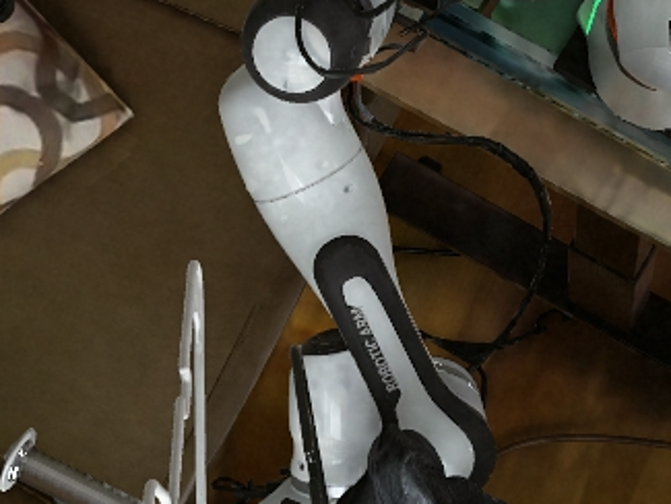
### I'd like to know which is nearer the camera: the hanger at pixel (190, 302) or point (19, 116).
hanger at pixel (190, 302)

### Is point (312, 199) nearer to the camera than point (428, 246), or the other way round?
point (312, 199)

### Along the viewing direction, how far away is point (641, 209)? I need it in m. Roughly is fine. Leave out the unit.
2.5

